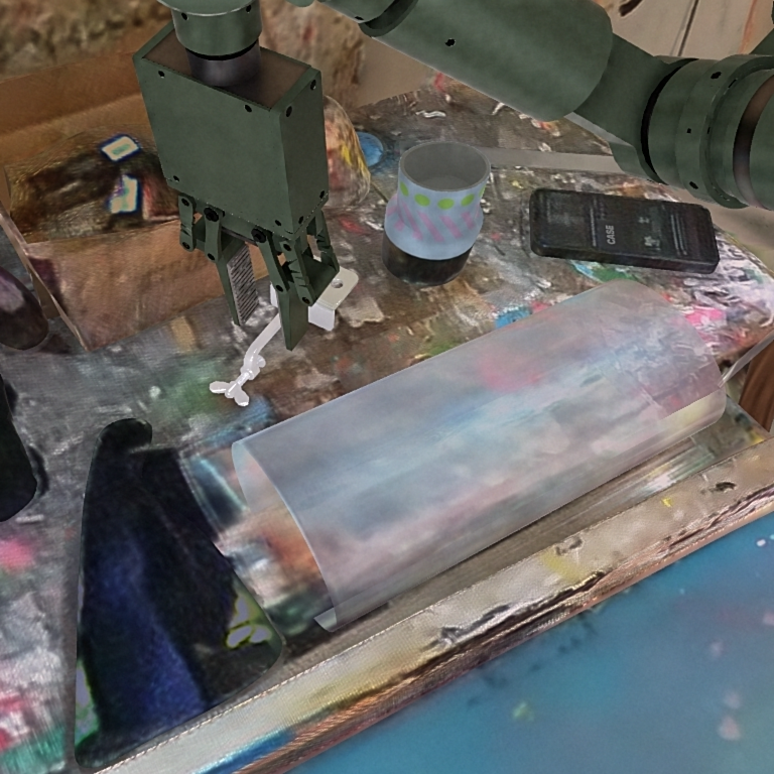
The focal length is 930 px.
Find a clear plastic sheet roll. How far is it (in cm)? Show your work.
Location: (470, 406)
Endpoints: (438, 353), (531, 522)
Span in pixels = sqrt((531 - 438)^2 + (522 - 353)^2) = 193 px
Real span ≈ 12.5 cm
Depth = focal length * real span / span in pixels = 930 * 12.5 / 193 = 60.2 cm
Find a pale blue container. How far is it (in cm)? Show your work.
Location: (434, 255)
Endpoints: (423, 286), (445, 141)
Span in pixels = sqrt((445 - 423)^2 + (286 - 141)^2) = 147 px
Real span ≈ 11.5 cm
Depth = focal length * real span / span in pixels = 930 * 11.5 / 147 = 72.8 cm
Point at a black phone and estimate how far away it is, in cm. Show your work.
Location: (658, 237)
Endpoints: (529, 220), (716, 240)
Span in pixels = sqrt((716 - 529)^2 + (240 - 220)^2) = 188 px
Real span ≈ 16.3 cm
Depth = focal length * real span / span in pixels = 930 * 16.3 / 188 = 80.6 cm
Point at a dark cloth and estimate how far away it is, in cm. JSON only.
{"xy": [134, 582], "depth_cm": 54.7}
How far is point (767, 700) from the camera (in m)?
0.54
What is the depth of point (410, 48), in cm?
41.6
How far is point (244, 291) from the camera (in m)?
0.65
